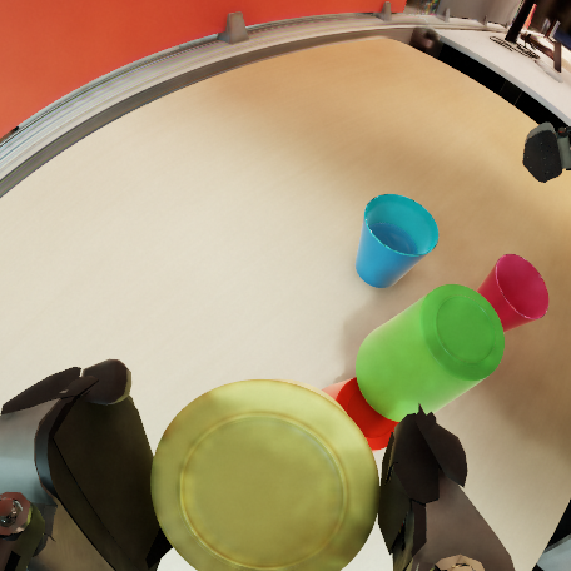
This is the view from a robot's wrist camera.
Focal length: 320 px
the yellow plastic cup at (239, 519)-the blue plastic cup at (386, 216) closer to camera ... yellow plastic cup
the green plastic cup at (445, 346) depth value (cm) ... 14.5
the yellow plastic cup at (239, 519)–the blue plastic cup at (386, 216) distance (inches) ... 12.4
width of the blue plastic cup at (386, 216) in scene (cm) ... 7.1
